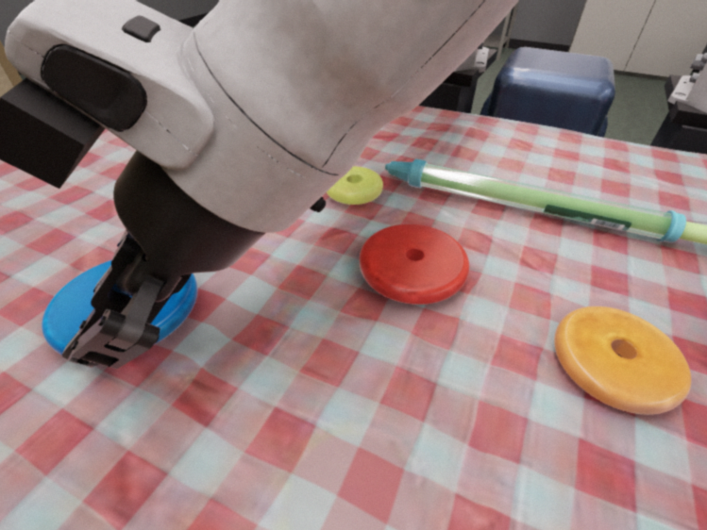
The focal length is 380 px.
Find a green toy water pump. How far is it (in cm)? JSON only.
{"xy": [521, 195], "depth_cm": 40.4}
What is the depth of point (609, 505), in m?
0.214
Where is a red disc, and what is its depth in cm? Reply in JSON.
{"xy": [433, 260], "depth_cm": 33.7}
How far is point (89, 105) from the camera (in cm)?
14.2
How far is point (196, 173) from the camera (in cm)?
15.8
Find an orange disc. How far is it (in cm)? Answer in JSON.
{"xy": [661, 367], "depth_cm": 26.3}
